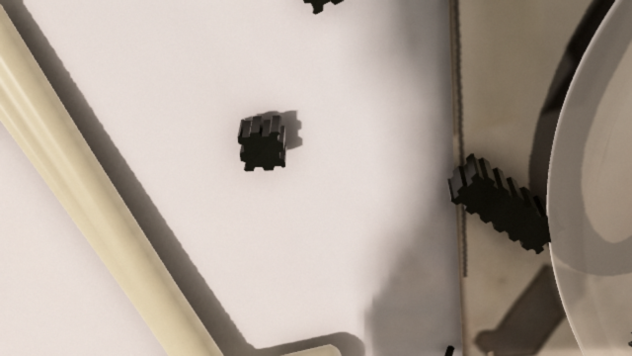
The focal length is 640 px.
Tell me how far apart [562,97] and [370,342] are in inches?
2.47

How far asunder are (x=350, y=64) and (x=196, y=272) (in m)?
0.051

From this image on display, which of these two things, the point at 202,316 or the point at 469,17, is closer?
the point at 469,17

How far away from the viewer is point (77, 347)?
0.134m

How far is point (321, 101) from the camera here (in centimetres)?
10.2

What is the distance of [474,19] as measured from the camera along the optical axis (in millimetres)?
93

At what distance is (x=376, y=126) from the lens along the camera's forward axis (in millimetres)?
105

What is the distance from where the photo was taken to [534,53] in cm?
9.6

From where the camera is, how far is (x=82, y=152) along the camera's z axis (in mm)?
102

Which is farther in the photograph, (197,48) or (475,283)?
(475,283)

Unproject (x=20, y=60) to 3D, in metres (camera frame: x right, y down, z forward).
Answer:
(-0.043, -0.017, 0.094)

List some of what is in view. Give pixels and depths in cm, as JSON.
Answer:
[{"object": "small black block", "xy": [255, 137], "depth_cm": 10.0}, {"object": "cream hammer", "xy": [163, 311], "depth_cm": 11.6}]

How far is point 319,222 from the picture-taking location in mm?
115

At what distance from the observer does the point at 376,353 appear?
0.439 ft

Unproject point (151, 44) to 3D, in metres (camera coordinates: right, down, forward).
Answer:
(-0.025, -0.020, 0.098)

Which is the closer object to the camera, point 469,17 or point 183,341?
point 469,17

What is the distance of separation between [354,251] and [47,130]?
0.057 m
